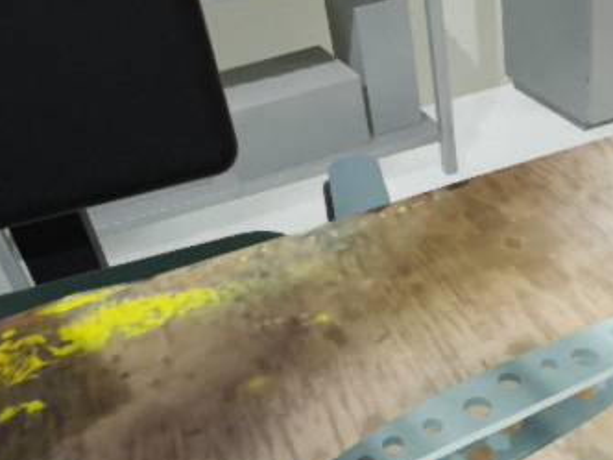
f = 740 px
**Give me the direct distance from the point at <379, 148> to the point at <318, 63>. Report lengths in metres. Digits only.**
0.26

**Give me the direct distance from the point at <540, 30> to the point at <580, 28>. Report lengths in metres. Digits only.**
0.19

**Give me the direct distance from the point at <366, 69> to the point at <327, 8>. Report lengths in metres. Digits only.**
0.27

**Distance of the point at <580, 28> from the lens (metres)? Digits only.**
1.68

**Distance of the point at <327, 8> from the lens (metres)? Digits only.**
1.87

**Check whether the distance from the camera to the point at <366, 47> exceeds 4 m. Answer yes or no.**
no

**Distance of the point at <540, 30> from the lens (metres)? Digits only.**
1.87

